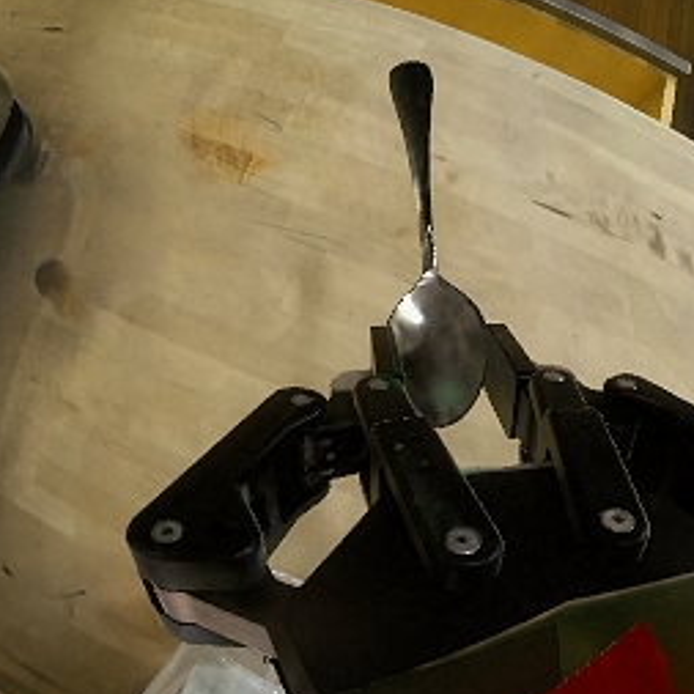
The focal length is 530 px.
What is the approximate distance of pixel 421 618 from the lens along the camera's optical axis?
0.221 feet

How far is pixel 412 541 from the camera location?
0.082 m

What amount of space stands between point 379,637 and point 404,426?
1.76 inches

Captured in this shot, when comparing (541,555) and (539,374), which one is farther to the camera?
(539,374)

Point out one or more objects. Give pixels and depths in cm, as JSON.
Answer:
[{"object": "silver spoon", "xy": [432, 374], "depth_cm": 17.5}]

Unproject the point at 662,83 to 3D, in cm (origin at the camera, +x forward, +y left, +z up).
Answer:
(43.4, -32.5, 26.9)

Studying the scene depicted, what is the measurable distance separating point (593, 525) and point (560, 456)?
0.020 metres

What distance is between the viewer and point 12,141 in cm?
30.7

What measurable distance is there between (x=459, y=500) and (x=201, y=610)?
0.047m

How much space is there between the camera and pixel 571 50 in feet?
1.506

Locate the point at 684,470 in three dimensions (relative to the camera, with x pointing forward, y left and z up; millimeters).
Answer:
(106, -79, -30)

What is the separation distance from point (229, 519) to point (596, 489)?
6.2 centimetres

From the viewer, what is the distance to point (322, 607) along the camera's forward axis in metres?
0.071

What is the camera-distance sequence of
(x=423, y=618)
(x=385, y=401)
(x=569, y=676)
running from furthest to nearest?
(x=385, y=401), (x=423, y=618), (x=569, y=676)

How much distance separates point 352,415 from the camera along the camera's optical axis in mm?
124

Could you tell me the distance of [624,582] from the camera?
6.9cm

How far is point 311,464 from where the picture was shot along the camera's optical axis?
121 millimetres

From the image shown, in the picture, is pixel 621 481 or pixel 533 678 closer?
pixel 533 678
